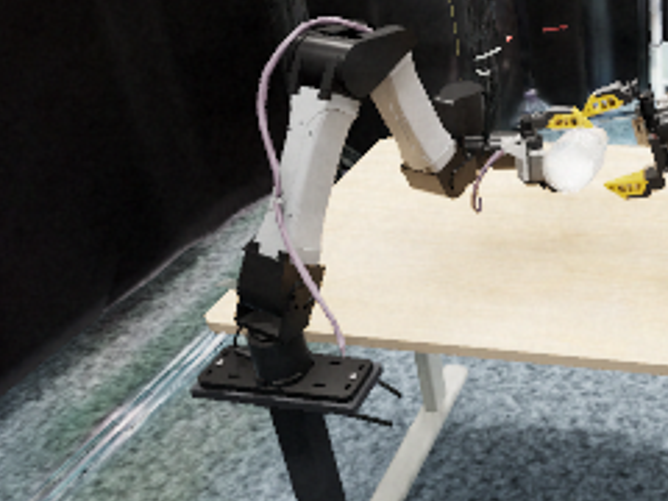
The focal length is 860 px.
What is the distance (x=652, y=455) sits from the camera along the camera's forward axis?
5.292 ft

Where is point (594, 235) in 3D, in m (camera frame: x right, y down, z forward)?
(0.385, -0.021, 1.221)

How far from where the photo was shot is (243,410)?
2.044 m

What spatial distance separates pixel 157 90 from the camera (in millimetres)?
2490

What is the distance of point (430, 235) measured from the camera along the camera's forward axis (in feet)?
4.339

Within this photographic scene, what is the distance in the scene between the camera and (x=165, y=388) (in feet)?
6.945

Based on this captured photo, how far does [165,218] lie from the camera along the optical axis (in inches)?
97.64

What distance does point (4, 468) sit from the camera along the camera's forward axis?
2.069 m

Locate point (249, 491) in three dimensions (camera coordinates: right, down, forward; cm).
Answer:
(-13.8, 46.6, 182.3)

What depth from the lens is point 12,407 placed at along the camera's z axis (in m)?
2.255

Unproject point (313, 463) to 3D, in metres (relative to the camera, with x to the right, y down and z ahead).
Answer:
(-0.011, 0.258, 1.114)

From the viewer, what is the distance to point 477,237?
1.286 meters

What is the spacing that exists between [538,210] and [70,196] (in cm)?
126.4
